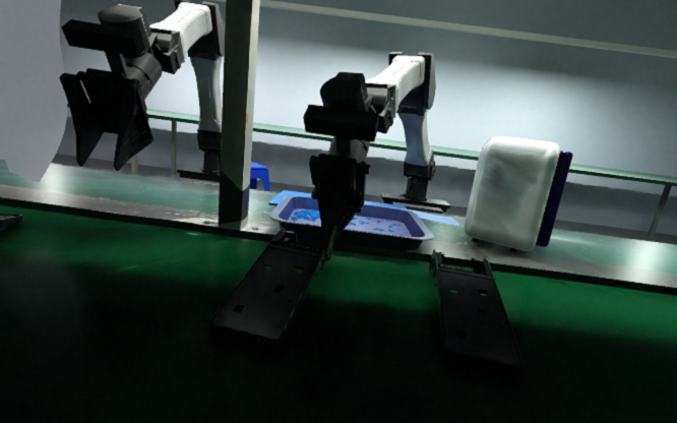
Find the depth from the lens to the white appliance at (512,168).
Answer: Estimated at 62.4 centimeters.
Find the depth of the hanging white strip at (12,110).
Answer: Estimated at 54.9 centimeters.
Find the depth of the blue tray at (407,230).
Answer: Estimated at 71.8 centimeters.
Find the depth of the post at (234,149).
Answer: Estimated at 55.9 centimeters.
